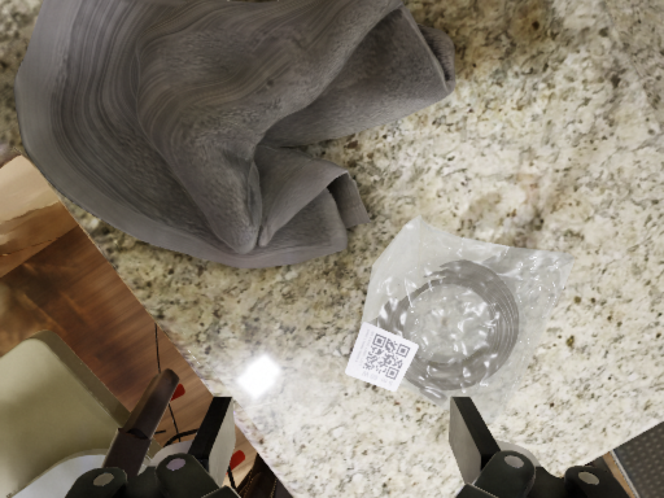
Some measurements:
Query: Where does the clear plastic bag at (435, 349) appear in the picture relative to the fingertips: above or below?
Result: above
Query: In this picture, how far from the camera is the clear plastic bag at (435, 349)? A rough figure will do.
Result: 16 in
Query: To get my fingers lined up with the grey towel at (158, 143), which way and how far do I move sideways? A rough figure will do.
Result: left by 5 in
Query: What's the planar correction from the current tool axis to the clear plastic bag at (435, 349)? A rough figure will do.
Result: right by 4 in; down by 3 in
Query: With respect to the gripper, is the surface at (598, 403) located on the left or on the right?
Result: right
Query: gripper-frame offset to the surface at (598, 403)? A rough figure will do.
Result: right by 10 in; down by 5 in; forward by 9 in
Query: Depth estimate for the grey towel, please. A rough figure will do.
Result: 12 in
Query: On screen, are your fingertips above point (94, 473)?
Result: yes
